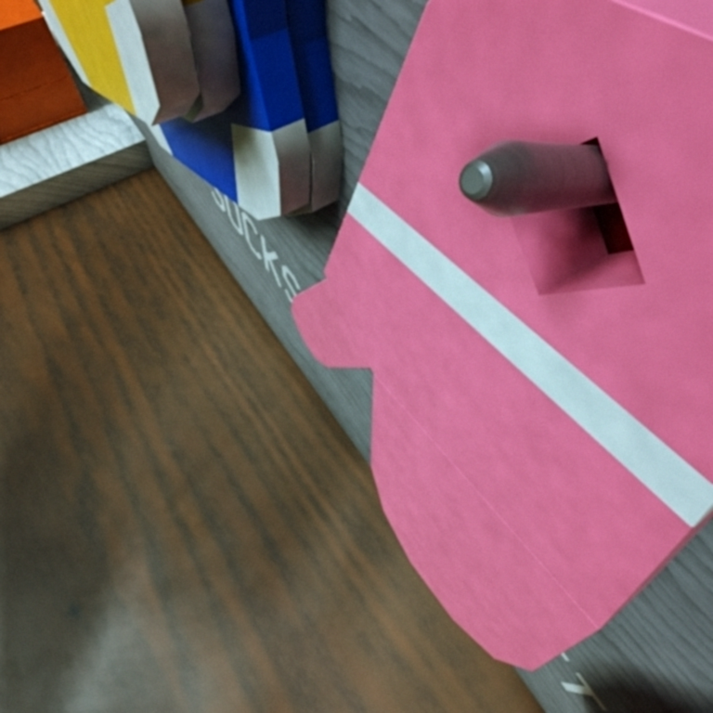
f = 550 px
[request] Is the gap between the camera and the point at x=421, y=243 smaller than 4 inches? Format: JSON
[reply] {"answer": true}
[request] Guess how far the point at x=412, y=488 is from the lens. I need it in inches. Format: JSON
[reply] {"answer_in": 4.8}
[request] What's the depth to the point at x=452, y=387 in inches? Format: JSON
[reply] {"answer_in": 3.3}
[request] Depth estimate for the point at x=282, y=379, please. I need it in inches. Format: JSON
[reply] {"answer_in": 10.7}
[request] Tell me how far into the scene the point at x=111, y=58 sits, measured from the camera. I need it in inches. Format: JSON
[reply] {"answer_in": 4.3}
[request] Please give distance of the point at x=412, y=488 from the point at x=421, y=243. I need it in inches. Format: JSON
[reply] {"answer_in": 2.6}
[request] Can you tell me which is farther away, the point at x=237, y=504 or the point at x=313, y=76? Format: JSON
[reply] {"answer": "point at x=237, y=504"}
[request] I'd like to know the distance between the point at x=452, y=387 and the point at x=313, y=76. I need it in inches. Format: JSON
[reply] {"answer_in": 2.6}
